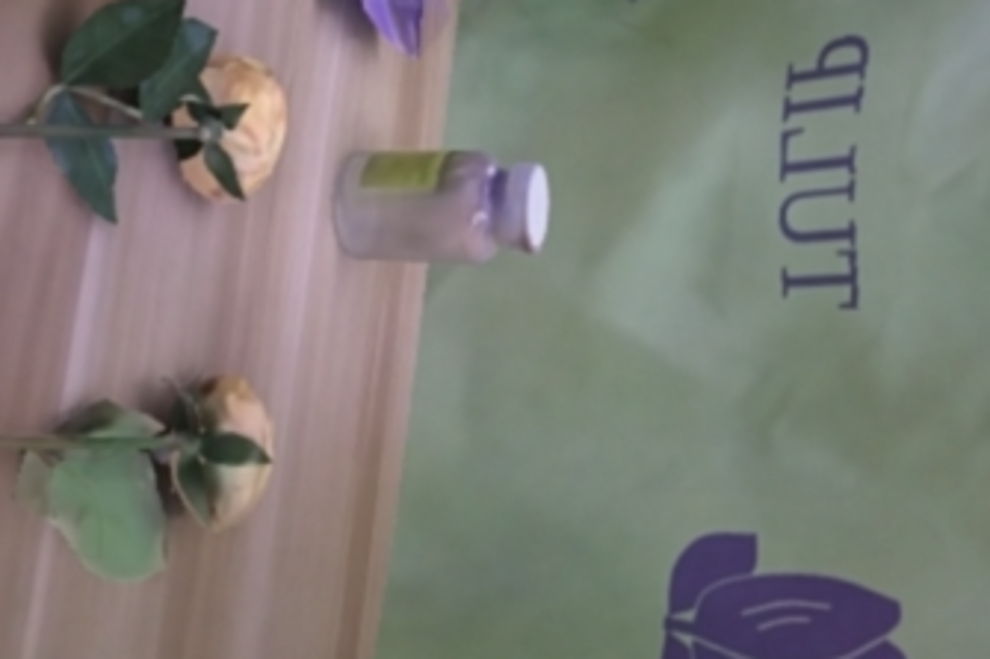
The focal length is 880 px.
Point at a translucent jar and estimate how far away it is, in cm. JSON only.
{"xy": [364, 214], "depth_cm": 50.1}
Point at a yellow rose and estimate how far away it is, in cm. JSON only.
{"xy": [211, 110], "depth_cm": 36.2}
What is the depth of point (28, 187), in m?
0.304
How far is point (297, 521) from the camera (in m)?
0.501
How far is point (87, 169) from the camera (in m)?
0.324
